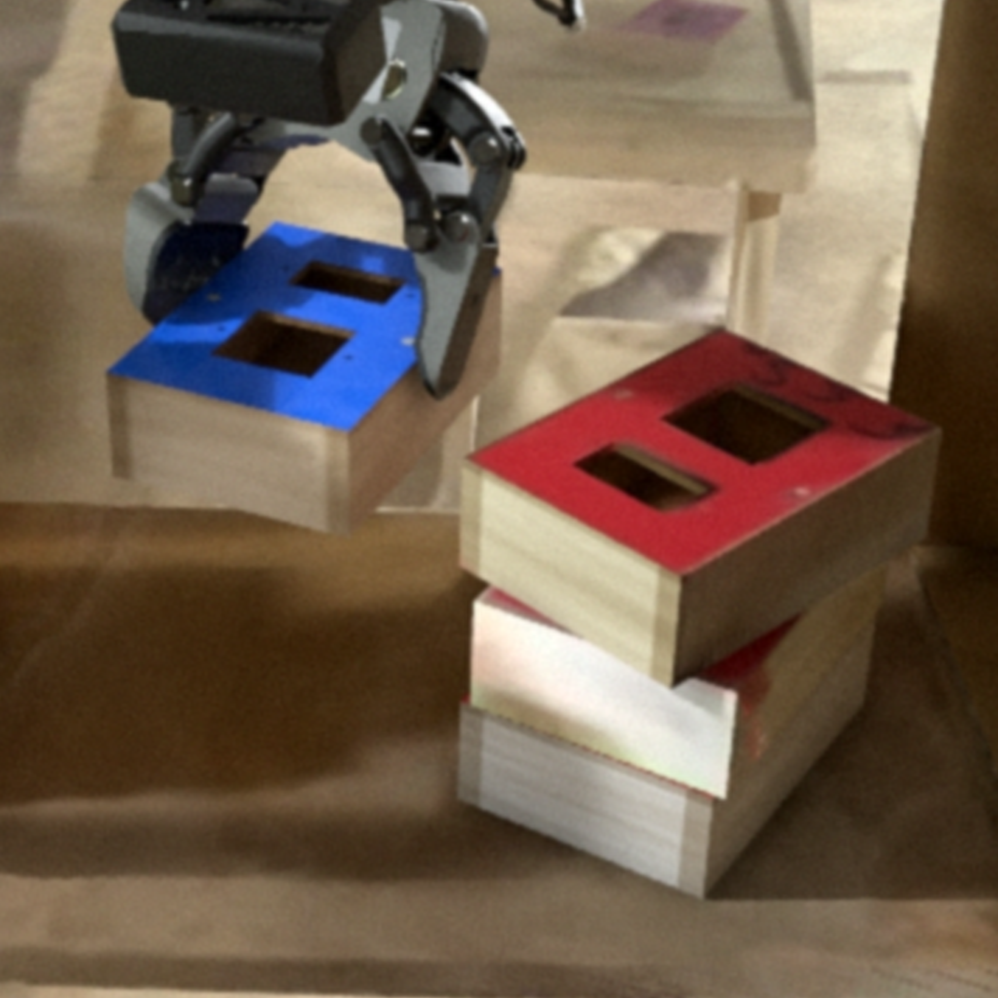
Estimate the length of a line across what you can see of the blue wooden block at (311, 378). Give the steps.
Physical size ≈ 10.7 cm
Edge pixels: (137, 343), (461, 410)
Size in pixels = √((461 - 137)² + (410 - 343)²) = 331 px
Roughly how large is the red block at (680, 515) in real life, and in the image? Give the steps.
Physical size ≈ 12.5 cm
Edge pixels: (516, 598), (896, 408)
Size in pixels = √((896 - 516)² + (598 - 408)²) = 425 px
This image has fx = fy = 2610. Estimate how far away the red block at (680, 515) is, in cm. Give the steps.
Distance from the camera = focal length × physical size / size in pixels = 2610 × 12.5 / 425 = 76.8 cm
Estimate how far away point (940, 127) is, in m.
0.80
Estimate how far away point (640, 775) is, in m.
0.74
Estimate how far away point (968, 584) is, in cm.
86.8
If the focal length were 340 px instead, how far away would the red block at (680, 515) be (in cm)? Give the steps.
Distance from the camera = focal length × physical size / size in pixels = 340 × 12.5 / 425 = 10.0 cm
